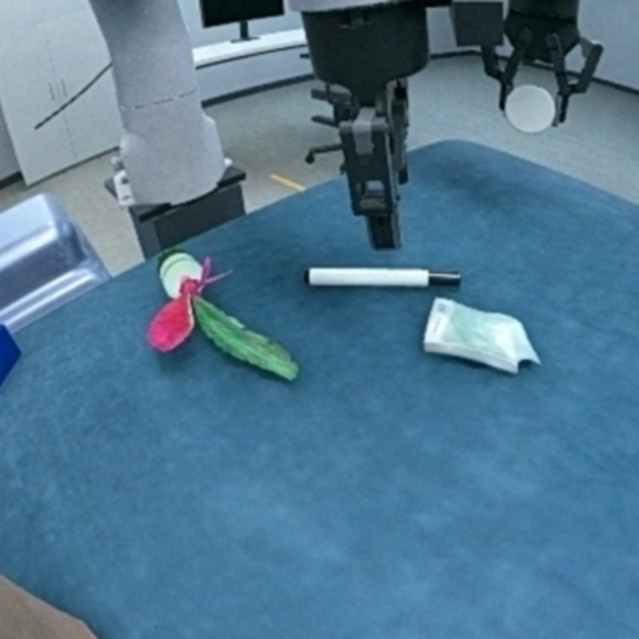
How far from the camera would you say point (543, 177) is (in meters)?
0.59

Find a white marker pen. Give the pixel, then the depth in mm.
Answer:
(321, 274), 418 mm

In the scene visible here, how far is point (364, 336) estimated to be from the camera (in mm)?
369

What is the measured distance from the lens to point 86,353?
1.259ft

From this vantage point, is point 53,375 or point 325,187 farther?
point 325,187

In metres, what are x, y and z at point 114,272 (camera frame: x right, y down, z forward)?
(-0.921, -0.204, 1.901)

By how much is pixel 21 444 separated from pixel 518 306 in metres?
0.44

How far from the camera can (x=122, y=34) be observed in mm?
437

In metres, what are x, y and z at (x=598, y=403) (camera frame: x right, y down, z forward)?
(0.205, 0.063, 0.289)

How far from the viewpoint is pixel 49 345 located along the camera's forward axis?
0.40 meters

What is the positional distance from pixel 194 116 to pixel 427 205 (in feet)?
1.08

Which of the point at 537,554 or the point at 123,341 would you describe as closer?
the point at 537,554

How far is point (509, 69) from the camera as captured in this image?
1.322ft

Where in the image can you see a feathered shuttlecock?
[256, 349]

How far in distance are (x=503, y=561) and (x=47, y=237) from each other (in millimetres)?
617

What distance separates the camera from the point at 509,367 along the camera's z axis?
0.32 meters

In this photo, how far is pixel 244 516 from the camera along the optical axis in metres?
0.26

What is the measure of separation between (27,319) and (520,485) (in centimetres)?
59.7

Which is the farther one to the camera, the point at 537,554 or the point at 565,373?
the point at 565,373
